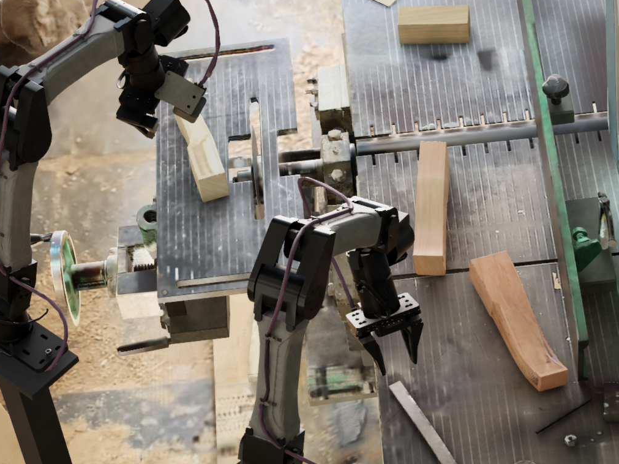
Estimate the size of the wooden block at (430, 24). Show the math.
True size ≈ 13.0 cm
Endpoints: (397, 25), (470, 23)
Size in the image = √((470 − 397)² + (25 − 23)²) = 73 px
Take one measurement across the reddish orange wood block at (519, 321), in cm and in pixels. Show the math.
True size ≈ 6.3 cm
Endpoints: (499, 331), (534, 314)
Size in the image = √((534 − 499)² + (331 − 314)²) = 39 px
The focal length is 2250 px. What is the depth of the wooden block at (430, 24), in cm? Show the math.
Distance = focal length × true size ÷ size in the image = 2250 × 13.0 ÷ 73 = 400.7 cm
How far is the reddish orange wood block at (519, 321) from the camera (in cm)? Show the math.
Distance = focal length × true size ÷ size in the image = 2250 × 6.3 ÷ 39 = 363.5 cm
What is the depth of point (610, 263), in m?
3.576
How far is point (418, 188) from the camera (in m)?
3.712
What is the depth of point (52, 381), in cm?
358.8
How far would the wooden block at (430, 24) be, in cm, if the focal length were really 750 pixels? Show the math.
Distance = focal length × true size ÷ size in the image = 750 × 13.0 ÷ 73 = 133.6 cm
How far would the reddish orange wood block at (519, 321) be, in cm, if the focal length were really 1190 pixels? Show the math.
Distance = focal length × true size ÷ size in the image = 1190 × 6.3 ÷ 39 = 192.2 cm
